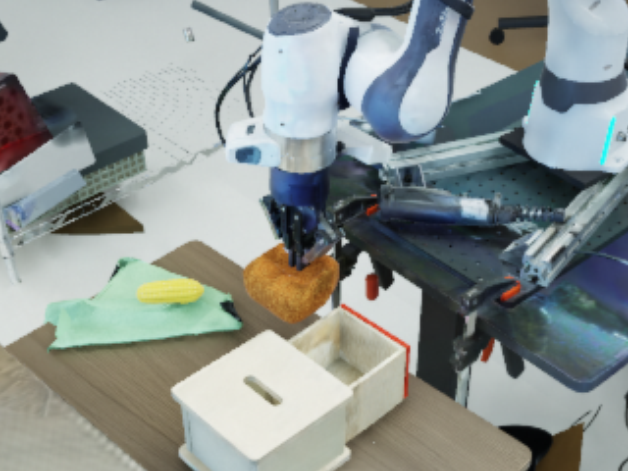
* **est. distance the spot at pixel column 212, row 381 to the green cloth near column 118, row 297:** 0.3 meters
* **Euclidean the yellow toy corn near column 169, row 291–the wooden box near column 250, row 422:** 0.3 meters
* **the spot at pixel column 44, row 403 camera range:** 1.1 meters
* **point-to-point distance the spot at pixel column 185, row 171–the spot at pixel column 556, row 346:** 1.9 meters
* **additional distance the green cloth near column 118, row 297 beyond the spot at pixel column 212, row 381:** 0.3 meters
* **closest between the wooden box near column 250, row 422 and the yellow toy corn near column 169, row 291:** the wooden box
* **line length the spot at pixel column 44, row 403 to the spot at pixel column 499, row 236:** 0.7 meters
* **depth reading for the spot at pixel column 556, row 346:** 1.3 meters
